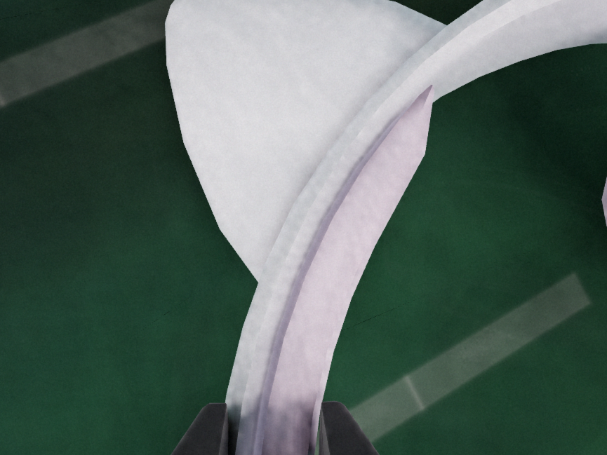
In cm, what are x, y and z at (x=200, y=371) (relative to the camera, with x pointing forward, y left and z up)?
(15.8, 2.2, -3.1)

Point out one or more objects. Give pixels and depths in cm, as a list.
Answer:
- white pink cat ear headphones (284, 122): 11.7 cm

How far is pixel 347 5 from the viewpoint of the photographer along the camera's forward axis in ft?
0.41

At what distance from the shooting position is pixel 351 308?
0.553 ft

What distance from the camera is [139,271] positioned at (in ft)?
0.52

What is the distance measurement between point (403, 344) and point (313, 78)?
0.252 feet

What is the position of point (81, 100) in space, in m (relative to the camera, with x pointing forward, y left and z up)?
(0.159, 0.048, 0.027)

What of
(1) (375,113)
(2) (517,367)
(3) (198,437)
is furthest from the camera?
(2) (517,367)

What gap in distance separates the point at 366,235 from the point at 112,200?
0.228 feet

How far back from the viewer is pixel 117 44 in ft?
0.53

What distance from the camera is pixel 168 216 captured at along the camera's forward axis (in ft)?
0.53

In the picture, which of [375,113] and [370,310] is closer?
[375,113]

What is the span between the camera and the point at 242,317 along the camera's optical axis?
162mm

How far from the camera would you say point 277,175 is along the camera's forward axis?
0.382 ft

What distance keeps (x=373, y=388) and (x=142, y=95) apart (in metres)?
0.08

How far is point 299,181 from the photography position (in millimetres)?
115

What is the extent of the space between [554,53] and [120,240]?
0.12 m

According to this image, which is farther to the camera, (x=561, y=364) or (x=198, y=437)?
(x=561, y=364)
